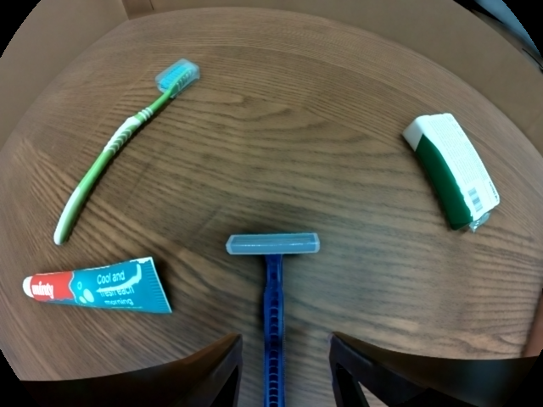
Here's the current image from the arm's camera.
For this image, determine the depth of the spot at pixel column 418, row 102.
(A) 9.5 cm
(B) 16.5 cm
(B) 16.5 cm
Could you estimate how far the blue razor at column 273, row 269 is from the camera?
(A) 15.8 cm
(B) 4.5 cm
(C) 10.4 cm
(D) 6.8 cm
(C) 10.4 cm
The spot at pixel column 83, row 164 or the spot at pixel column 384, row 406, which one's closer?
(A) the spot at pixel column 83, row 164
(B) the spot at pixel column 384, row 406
(B) the spot at pixel column 384, row 406
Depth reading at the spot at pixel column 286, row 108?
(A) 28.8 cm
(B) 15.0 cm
(B) 15.0 cm
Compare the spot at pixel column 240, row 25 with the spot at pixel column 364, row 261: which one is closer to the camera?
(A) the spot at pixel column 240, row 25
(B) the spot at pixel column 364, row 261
(B) the spot at pixel column 364, row 261
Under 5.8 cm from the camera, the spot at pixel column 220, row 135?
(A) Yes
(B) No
(B) No
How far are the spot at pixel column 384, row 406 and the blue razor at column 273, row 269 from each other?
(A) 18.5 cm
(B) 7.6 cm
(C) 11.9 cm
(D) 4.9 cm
(C) 11.9 cm
